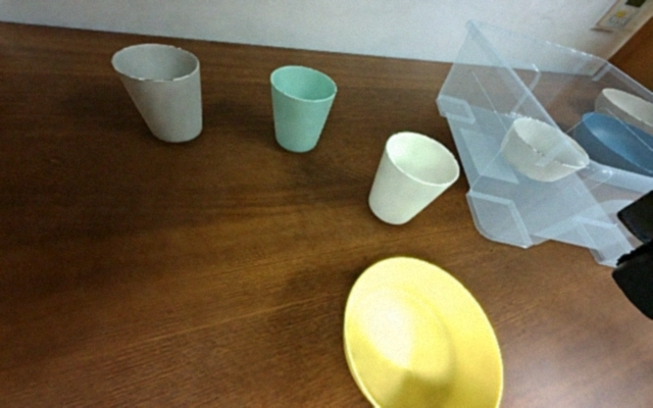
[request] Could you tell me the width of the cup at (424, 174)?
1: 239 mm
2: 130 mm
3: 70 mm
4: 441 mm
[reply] 3
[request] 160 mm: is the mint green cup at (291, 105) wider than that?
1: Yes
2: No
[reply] 2
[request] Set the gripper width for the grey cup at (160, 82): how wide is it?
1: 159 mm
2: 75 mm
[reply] 2
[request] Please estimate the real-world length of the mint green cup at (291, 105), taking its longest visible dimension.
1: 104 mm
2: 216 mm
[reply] 1
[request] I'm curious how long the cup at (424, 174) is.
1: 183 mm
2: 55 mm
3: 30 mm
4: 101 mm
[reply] 4
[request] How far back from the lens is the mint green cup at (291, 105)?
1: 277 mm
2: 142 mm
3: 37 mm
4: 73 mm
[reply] 1
